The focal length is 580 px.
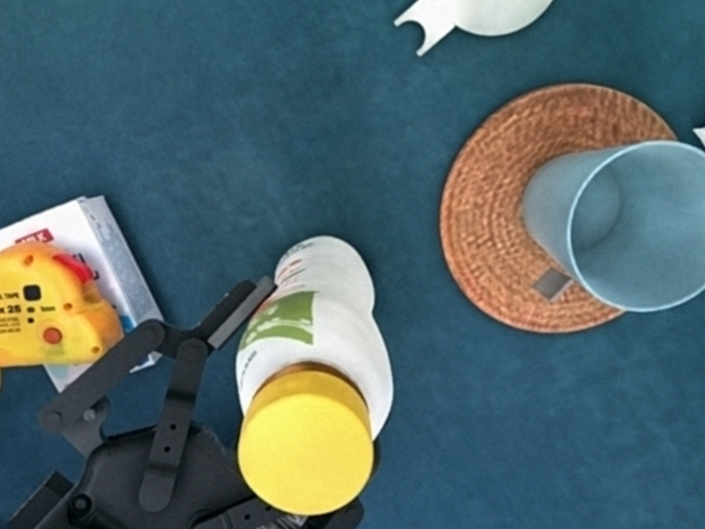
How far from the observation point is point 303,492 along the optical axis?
0.17 m

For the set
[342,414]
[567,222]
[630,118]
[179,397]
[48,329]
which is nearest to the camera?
[342,414]

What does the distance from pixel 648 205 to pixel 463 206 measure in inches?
4.05

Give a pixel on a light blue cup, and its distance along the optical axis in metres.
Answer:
[645, 211], 0.343 metres

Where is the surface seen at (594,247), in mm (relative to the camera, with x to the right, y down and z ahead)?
(150, -10, 368)

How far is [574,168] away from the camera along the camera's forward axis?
298mm

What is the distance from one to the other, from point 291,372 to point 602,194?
26.3 cm

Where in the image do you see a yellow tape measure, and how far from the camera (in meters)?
(36, 318), 0.306 meters

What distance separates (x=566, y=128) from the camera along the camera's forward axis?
362 millimetres

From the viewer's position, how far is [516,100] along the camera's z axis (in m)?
0.36

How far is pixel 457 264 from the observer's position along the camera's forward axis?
0.38m

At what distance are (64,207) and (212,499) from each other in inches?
7.61

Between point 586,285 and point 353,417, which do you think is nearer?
point 353,417

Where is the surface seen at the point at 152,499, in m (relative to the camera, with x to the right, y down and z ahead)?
(-0.079, 0.092, 0.223)

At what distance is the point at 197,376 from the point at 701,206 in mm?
254

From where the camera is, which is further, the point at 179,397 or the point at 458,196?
the point at 458,196

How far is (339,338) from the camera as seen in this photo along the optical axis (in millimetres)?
199

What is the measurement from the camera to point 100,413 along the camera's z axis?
234 mm

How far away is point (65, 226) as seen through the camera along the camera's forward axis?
0.33 m
